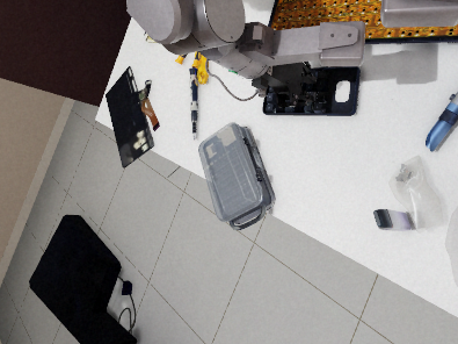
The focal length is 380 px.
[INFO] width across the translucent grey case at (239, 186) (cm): 11
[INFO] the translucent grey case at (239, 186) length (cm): 18
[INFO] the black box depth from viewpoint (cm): 203
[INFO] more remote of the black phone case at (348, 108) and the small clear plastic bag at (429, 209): black phone case
